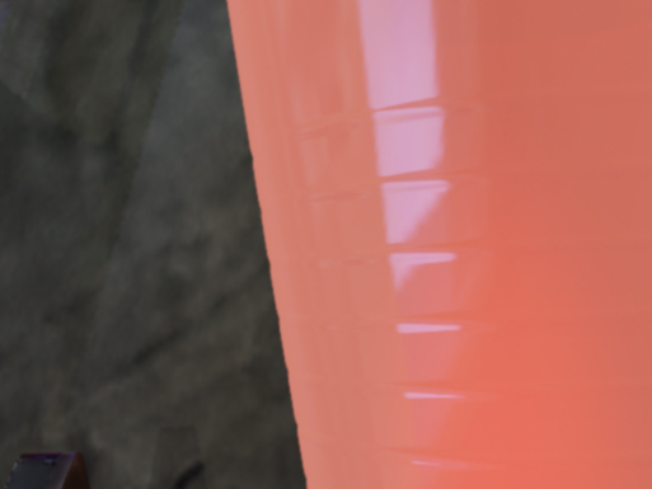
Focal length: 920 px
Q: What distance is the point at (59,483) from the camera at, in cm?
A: about 10.6 cm
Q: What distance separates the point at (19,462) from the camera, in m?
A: about 0.109 m
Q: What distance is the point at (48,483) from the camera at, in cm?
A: about 10.6 cm
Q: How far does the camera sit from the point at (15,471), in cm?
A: about 10.8 cm
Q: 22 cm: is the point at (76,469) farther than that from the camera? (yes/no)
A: no
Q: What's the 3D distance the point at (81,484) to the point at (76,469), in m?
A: about 0.003 m
